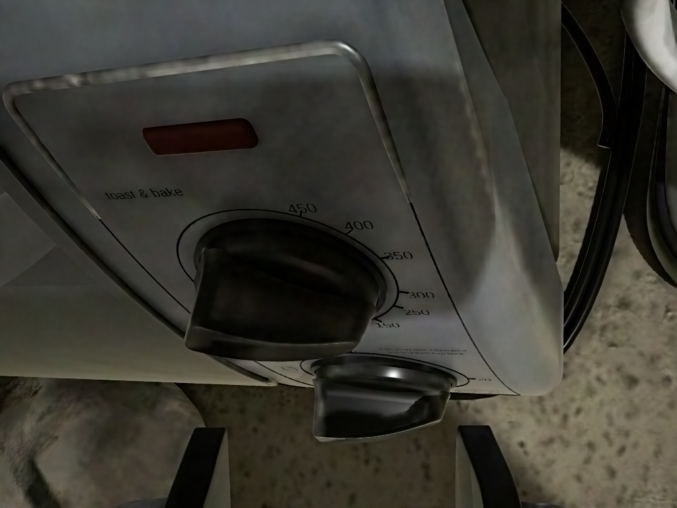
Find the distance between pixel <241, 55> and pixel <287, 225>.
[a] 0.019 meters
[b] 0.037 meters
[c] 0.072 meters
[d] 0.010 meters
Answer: b
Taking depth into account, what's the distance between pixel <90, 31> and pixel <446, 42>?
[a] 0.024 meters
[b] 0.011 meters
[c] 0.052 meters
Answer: c
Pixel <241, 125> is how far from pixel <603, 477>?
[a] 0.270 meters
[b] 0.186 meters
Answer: b
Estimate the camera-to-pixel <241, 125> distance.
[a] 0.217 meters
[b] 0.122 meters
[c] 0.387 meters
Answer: b
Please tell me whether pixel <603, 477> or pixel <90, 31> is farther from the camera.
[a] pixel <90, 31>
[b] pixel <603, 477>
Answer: b
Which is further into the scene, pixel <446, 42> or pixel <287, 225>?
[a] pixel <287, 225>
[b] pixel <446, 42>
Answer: a
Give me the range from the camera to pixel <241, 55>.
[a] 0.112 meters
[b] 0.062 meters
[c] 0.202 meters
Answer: a
